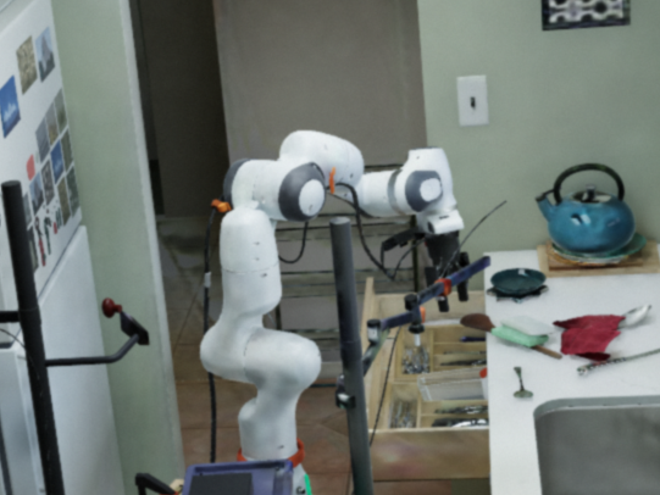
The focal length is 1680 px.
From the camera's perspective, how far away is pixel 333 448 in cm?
528.3

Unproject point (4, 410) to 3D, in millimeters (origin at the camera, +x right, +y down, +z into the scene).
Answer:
(-680, 340, 3496)

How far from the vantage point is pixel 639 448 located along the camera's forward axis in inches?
134.67

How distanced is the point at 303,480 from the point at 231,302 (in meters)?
0.402

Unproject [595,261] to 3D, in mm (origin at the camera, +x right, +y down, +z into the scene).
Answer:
(628, 33, 4014)

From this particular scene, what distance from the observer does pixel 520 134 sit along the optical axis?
409.8 cm

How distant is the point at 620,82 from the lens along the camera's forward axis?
158.90 inches

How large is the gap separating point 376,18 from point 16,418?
2.271 metres

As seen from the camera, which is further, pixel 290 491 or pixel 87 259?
pixel 87 259

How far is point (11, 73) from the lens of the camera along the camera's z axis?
3.559m

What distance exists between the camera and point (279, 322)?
5542mm

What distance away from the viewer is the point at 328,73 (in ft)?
17.730

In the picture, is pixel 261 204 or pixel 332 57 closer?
pixel 261 204

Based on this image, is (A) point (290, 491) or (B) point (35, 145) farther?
(B) point (35, 145)

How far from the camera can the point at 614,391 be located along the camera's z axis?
11.188ft

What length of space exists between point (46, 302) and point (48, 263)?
4.04 inches

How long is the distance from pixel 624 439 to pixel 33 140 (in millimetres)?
1425

